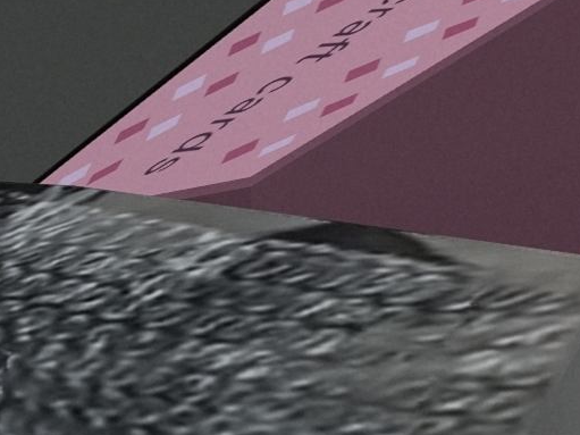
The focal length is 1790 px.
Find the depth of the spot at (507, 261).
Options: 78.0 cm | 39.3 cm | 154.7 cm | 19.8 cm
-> 39.3 cm
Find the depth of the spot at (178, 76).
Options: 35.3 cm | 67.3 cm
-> 67.3 cm
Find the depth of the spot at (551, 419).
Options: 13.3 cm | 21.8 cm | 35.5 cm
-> 35.5 cm
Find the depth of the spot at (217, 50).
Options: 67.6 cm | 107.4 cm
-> 67.6 cm
